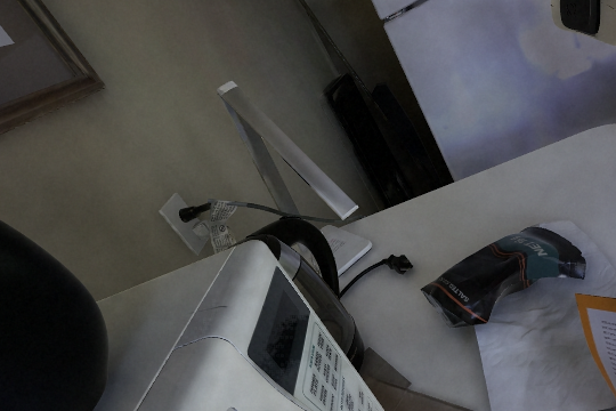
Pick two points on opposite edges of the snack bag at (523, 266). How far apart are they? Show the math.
Physical size ≈ 18.6 cm
Edge pixels: (434, 307), (572, 245)
Apparent size = √((572 - 434)² + (307 - 245)²) = 151 px
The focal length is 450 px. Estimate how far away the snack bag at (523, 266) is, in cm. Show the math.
Distance = focal length · physical size / apparent size = 450 · 18.6 / 151 = 55.4 cm
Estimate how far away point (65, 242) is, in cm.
61.5
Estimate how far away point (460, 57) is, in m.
1.361
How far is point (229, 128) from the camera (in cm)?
112.6
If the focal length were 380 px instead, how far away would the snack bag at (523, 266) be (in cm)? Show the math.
Distance = focal length · physical size / apparent size = 380 · 18.6 / 151 = 46.8 cm
